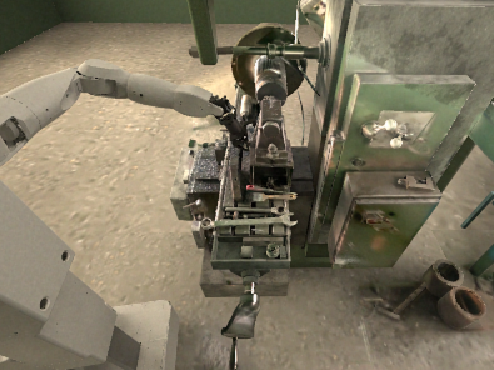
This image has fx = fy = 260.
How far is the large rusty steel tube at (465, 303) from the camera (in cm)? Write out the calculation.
Real span ≈ 25.0 cm
Edge pixels: (444, 320), (478, 295)
Apparent span = √((478 - 444)² + (320 - 295)²) = 42 px
Distance = focal length · real span / apparent span = 260 · 25.0 / 42 = 154.8 cm
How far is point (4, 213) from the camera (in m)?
0.535
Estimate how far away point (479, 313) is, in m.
1.466
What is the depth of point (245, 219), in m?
0.869
